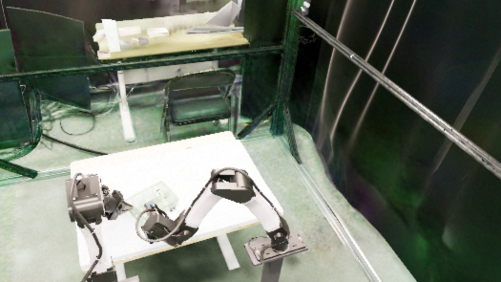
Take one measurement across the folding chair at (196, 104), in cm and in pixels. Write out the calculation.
Physical span ≈ 42.9 cm
Endpoints: (164, 102), (230, 108)
Span in pixels = √((230 − 164)² + (108 − 102)²) = 66 px
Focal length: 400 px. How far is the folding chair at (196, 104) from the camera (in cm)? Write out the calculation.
Depth = focal length × physical span / span in pixels = 400 × 42.9 / 66 = 260.0 cm
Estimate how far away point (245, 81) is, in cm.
292.3
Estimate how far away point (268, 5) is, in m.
2.566
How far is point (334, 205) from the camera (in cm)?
252.8
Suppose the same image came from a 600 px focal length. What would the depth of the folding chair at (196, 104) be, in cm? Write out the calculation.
Depth = focal length × physical span / span in pixels = 600 × 42.9 / 66 = 390.0 cm
